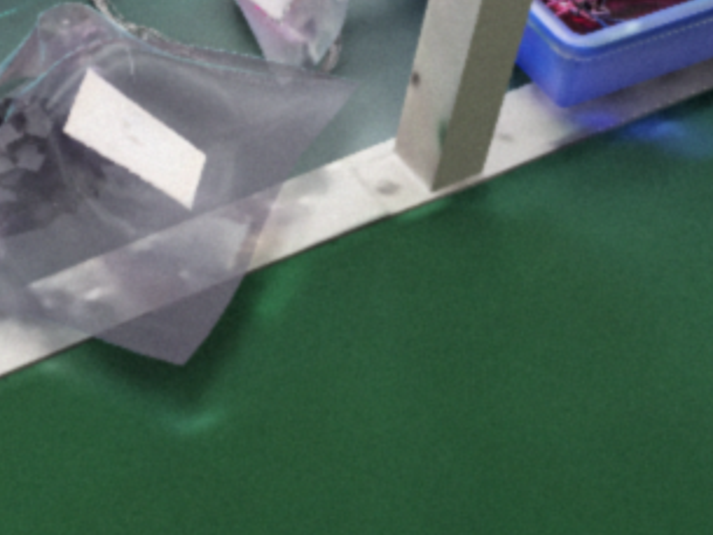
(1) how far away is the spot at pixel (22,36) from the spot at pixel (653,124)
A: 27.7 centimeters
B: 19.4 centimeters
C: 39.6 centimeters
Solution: C
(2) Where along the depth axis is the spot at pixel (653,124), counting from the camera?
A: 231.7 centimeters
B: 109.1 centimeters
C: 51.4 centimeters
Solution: B
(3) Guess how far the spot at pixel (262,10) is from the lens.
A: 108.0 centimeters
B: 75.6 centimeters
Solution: A
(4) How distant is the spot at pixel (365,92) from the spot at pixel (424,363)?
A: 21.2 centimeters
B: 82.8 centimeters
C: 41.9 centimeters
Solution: A
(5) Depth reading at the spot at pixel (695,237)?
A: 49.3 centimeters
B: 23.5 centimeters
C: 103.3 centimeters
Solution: C
